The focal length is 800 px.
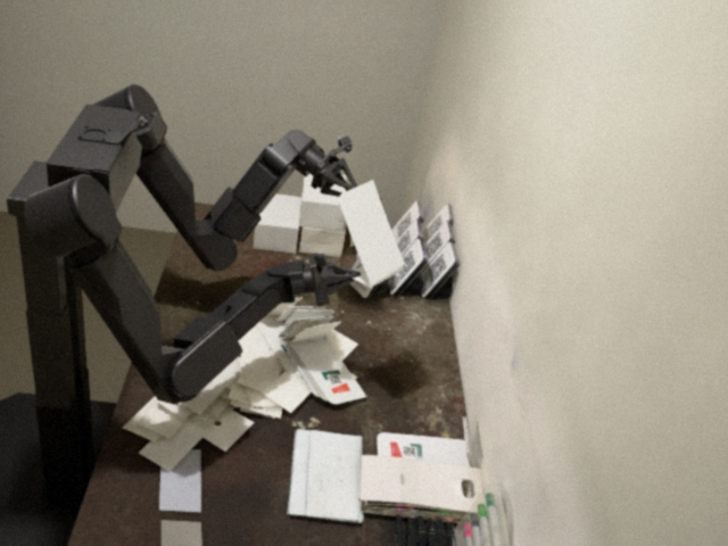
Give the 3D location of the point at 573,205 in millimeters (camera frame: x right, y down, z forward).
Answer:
(347, -112, 1313)

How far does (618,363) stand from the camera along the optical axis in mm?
1067

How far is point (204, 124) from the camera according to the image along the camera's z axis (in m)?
3.247

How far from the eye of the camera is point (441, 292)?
7.167ft

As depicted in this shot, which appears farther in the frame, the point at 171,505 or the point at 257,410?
the point at 257,410

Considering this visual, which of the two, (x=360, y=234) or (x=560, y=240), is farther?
(x=360, y=234)

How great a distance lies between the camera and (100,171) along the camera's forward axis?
4.685ft

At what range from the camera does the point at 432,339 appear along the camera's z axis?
6.734ft

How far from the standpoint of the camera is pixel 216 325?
61.48 inches

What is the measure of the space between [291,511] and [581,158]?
854 millimetres

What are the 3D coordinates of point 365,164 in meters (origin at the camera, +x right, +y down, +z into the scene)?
(0.007, -0.458, 3.355)

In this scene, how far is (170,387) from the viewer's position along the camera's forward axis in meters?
1.499

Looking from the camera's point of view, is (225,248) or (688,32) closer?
(688,32)

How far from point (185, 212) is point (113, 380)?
1185 mm

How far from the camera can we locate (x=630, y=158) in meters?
1.112

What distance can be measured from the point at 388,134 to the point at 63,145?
1944 millimetres

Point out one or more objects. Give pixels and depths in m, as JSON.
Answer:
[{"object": "slotted card", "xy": [430, 486], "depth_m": 1.607}, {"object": "white bent stand", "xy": [383, 257], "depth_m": 1.695}, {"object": "white rectangular slab", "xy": [333, 451], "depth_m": 1.679}]

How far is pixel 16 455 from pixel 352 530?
1.103 metres
